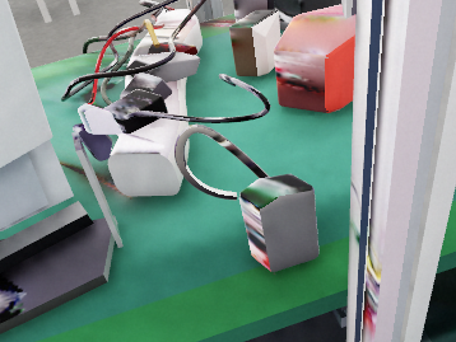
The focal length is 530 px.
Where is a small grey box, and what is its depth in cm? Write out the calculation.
Pixel: (293, 202)
Opposite edges: (246, 229), (315, 214)
Size in the image = sqrt((315 - 246)**2 + (229 - 214)**2) = 71 px
Physical size ~ 5.1 cm
Distance = focal length * physical size / size in the image = 530 * 5.1 / 71 = 38.1 cm
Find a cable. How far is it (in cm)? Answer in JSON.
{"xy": [148, 24], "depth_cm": 52.0}
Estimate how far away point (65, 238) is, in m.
0.430
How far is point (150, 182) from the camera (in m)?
0.465
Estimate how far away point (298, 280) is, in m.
0.393
